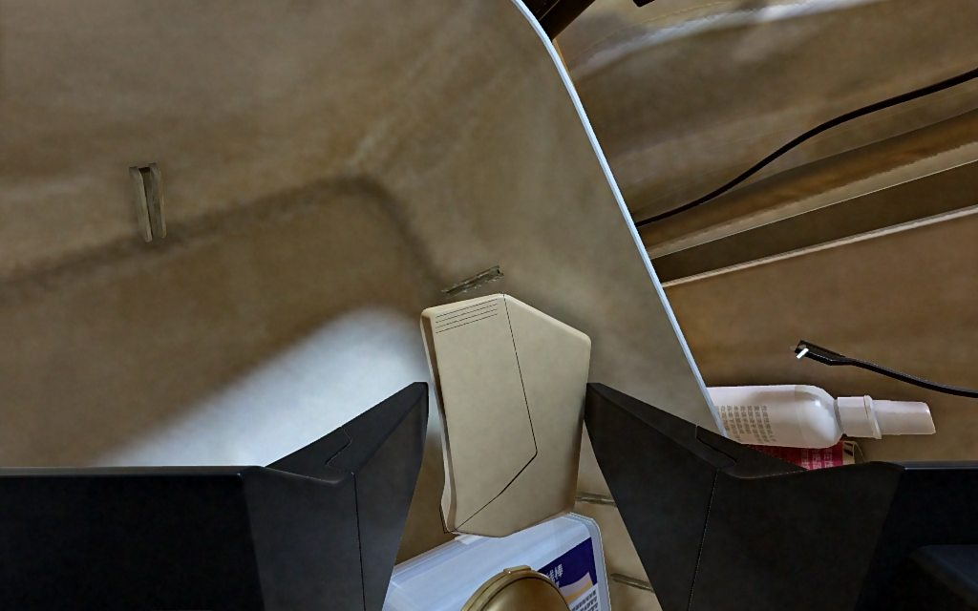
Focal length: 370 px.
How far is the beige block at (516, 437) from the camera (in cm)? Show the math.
Physical size: about 6.2 cm
Edges: (501, 293), (527, 528)
Size in pixels = sqrt((527 - 501)^2 + (528 - 293)^2) = 236 px
Distance = focal length * physical size / size in pixels = 370 * 6.2 / 236 = 9.7 cm
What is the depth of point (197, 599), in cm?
3.4
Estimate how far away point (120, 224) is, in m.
0.09
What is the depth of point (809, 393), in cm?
24.9
